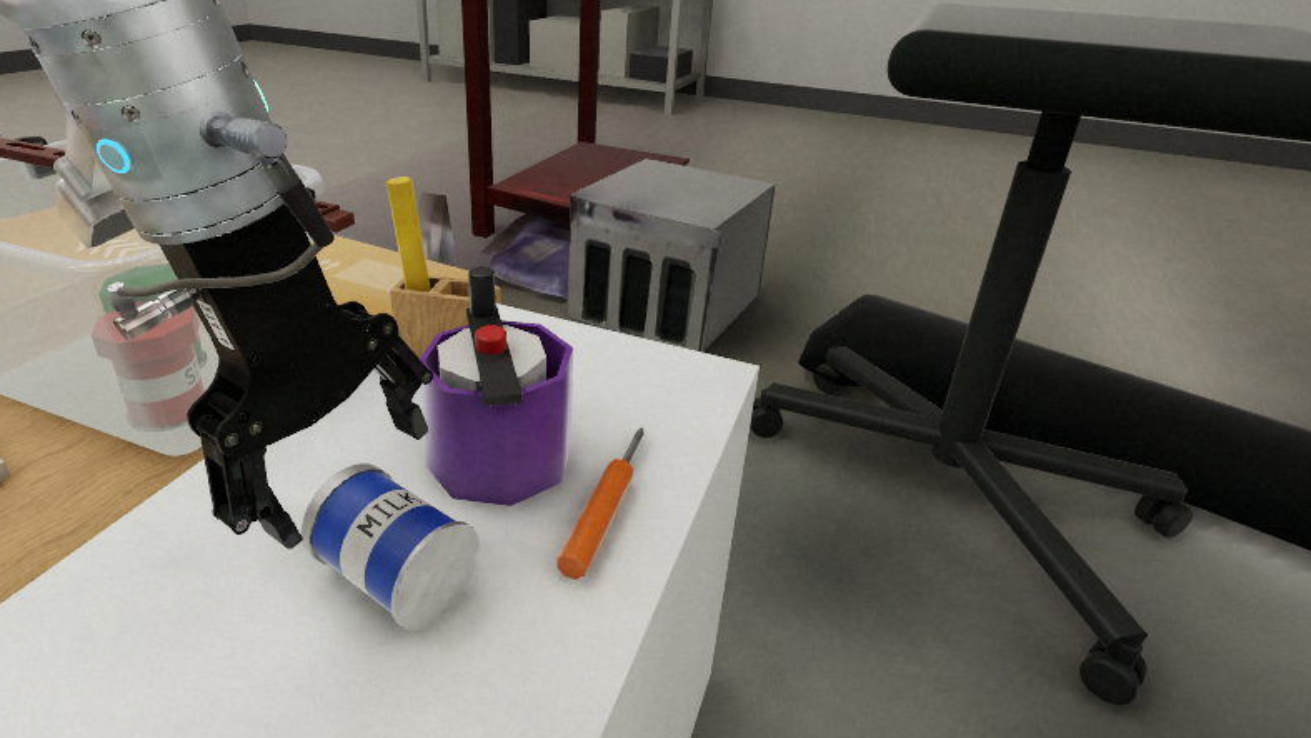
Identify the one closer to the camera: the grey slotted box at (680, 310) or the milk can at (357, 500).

milk can

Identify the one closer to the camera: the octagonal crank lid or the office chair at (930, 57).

octagonal crank lid

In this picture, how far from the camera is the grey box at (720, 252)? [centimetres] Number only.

126

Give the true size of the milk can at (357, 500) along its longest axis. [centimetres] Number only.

9

